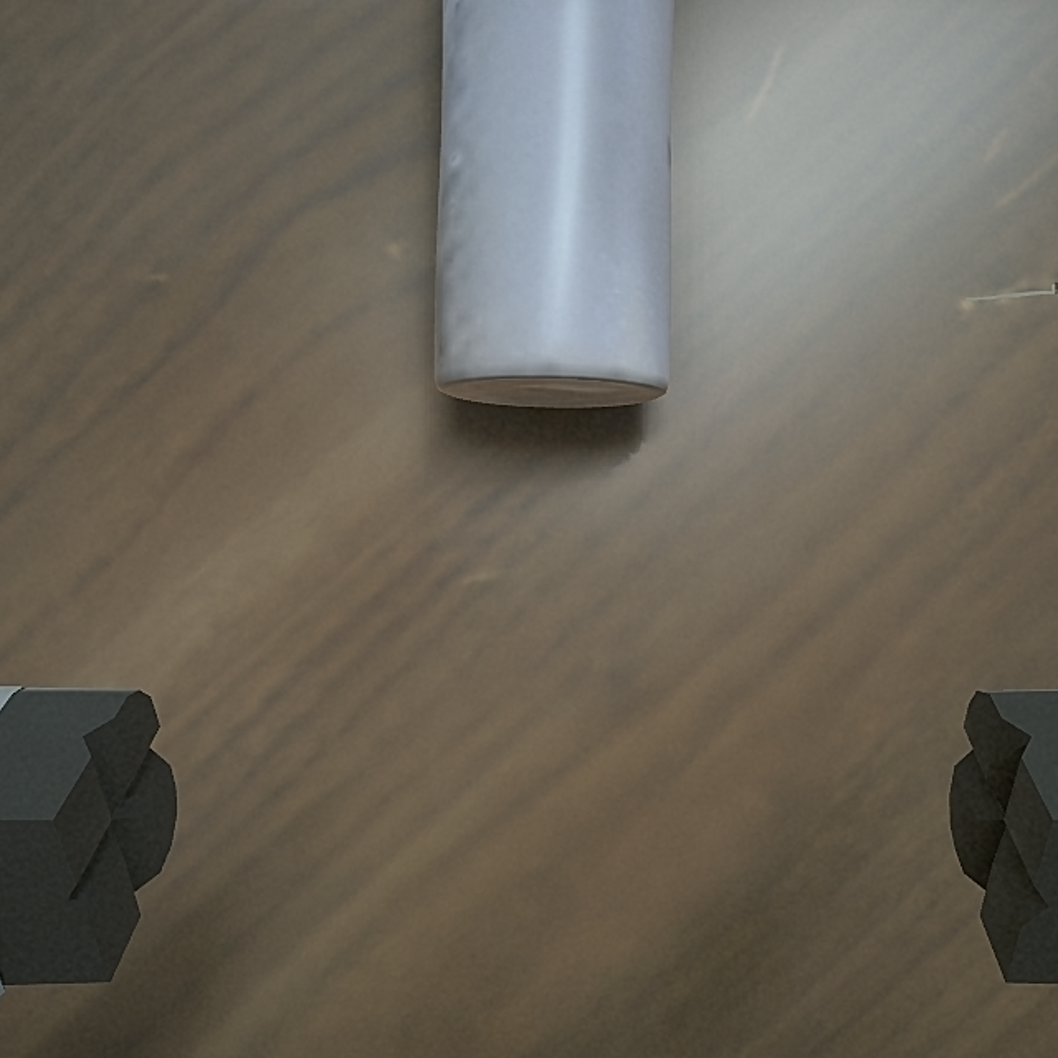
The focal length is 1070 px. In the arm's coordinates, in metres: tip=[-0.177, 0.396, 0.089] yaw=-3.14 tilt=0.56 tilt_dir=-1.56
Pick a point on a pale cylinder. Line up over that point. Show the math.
Pale cylinder: at (519, 136)
Going straight down, the gripper lands at: (579, 659)
Error right in the image: about -0.008 m
Error up in the image: about 0.074 m
Image right, in the arm's axes = (cos(yaw), sin(yaw)) = (cos(-3.14), sin(-3.14)) = (-1.000, -0.002)
Image up, in the arm's axes = (-sin(yaw), cos(yaw)) = (0.002, -1.000)
Move = error right * image right + error up * image up = -0.008 * (-1.000, -0.002) + 0.074 * (0.002, -1.000) = (0.008, -0.074) m
Goal = tip + move = (-0.177, 0.396) + (0.008, -0.074) = (-0.169, 0.322) m
Length of the move = sqrt(0.008^2 + (-0.074)^2) = 0.074 m
Lined up to begin with (within 0.02 m)? 0.074 >= 0.02, so no
